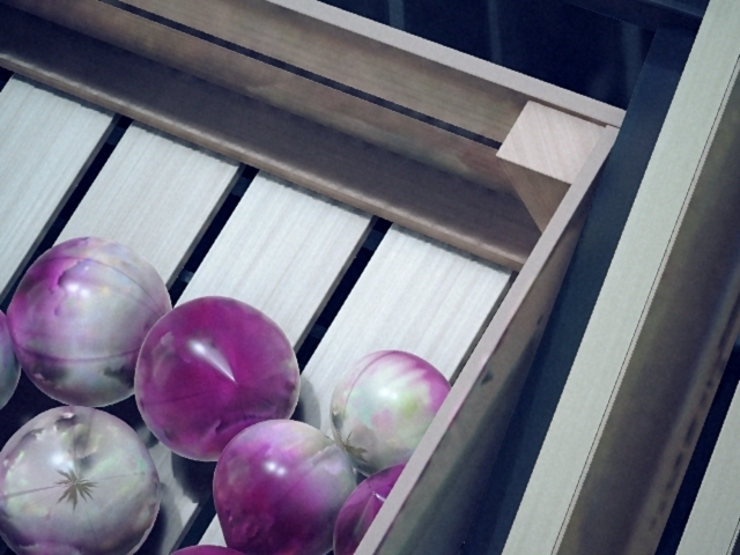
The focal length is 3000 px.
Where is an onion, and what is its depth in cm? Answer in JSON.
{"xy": [223, 375], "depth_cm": 120.3}
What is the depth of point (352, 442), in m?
1.19
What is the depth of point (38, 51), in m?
1.38
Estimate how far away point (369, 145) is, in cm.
129.2
